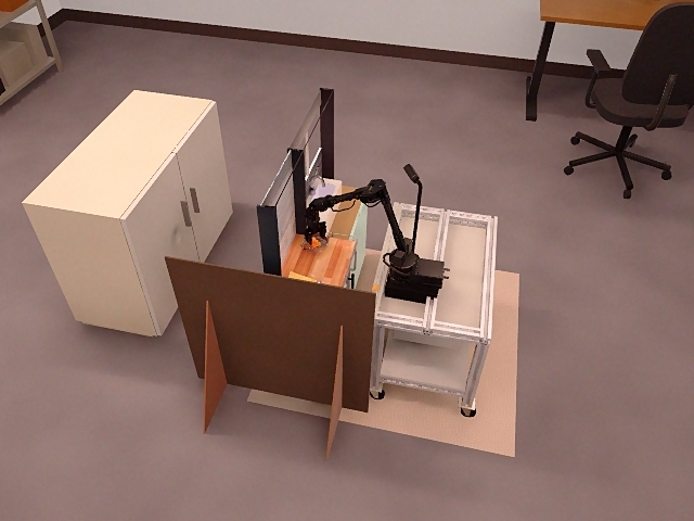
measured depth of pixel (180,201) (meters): 2.5
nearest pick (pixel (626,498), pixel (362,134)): pixel (626,498)
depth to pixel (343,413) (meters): 2.4
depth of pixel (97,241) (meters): 2.2
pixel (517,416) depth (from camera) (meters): 2.4
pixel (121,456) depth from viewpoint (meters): 2.2
